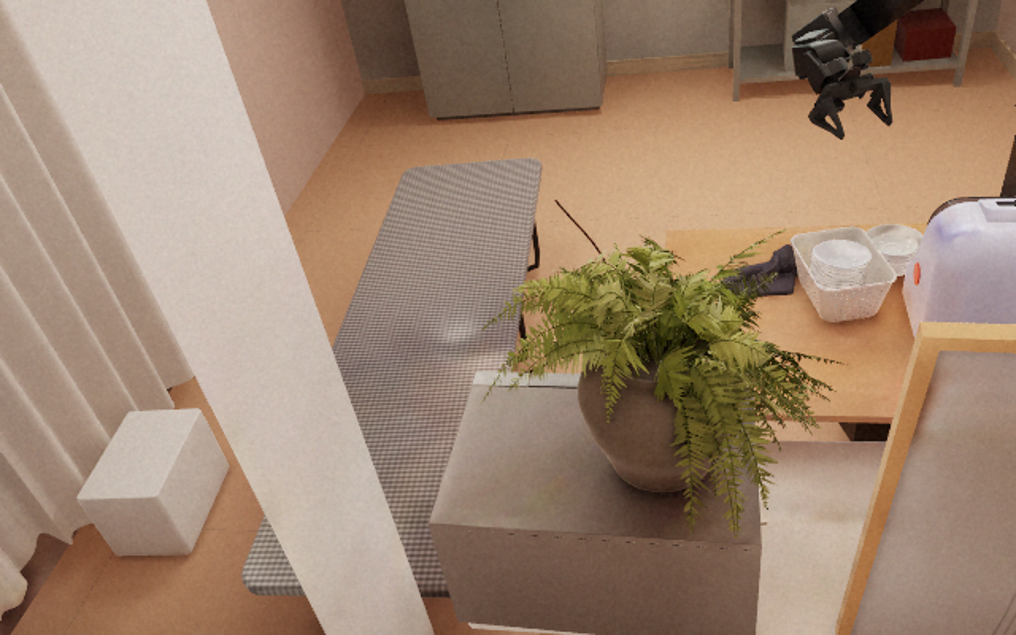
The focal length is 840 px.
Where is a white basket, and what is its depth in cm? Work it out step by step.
Position in the image: (873, 299)
Opposite edges: (800, 281), (890, 266)
Size in pixels = √((890 - 800)² + (281 - 266)²) = 91 px
Physical size ≈ 17.1 cm
Depth = focal length × physical size / size in pixels = 840 × 17.1 / 91 = 157.8 cm
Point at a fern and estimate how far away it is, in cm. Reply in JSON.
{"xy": [688, 396], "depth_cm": 104.3}
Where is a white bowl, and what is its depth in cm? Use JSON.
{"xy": [856, 254], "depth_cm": 165.4}
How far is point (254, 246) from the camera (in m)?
1.073
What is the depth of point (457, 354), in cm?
231.8
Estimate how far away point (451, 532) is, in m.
1.177
